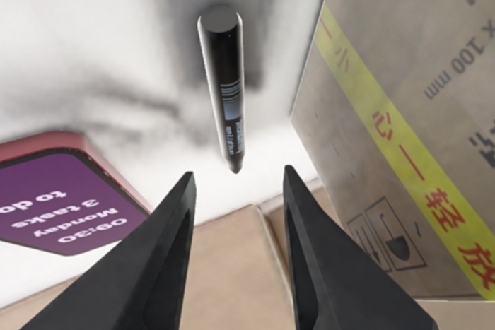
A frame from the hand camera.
- Is the spot at pixel (216, 250) to your left, gripper-wise?
- Yep
- Say whether the black marker pen is less than 2 centimetres from the pincer tips.
- Nope
- What's the distance from the claw tips to the spot at pixel (26, 249)? Answer in a sentence.
- The gap between the jaw tips and the spot at pixel (26, 249) is about 19.2 centimetres.
- The spot at pixel (216, 250) — how far ahead of the fingertips along the approach axis? Answer in a sentence.
- In the gripper's forward direction, the gap from the tips to the spot at pixel (216, 250) measures 7.2 centimetres.
